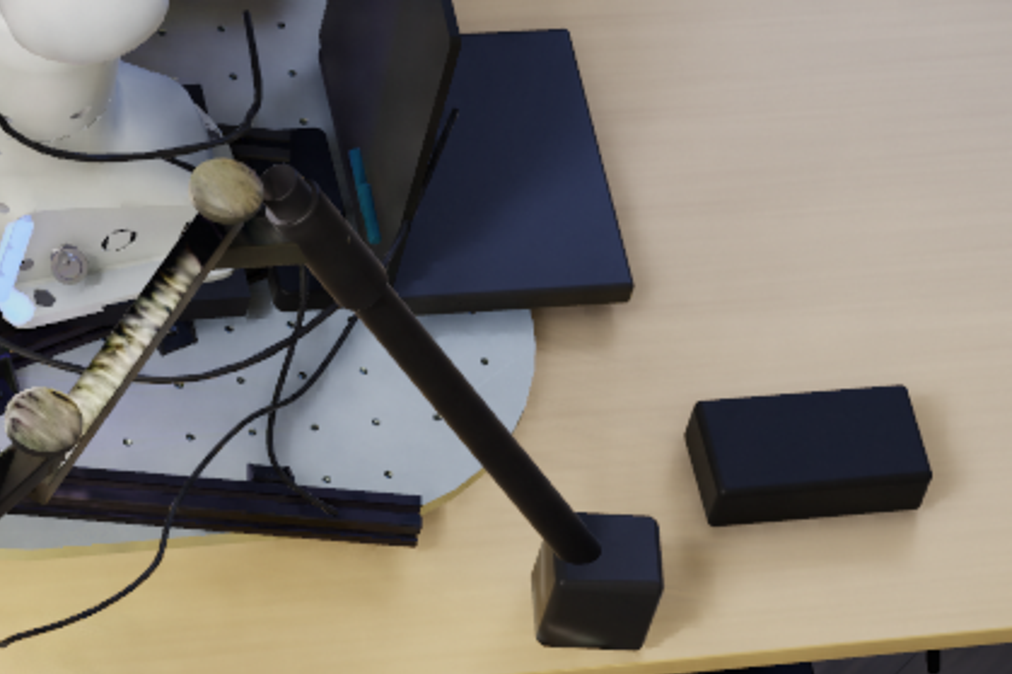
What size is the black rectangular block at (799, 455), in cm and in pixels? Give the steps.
Actual size ~ 15.1 cm
Edges: (691, 465), (924, 445)
Size in the image = sqrt((924 - 691)**2 + (465 - 445)**2) = 234 px
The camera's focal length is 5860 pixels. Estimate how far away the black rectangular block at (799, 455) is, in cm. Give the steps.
Depth = focal length * actual size / size in the image = 5860 * 15.1 / 234 = 378.1 cm
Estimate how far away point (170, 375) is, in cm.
370.1
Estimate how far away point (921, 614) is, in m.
3.740
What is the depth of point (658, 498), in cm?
374.5
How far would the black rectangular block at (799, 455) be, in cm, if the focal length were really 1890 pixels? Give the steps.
Depth = focal length * actual size / size in the image = 1890 * 15.1 / 234 = 122.0 cm
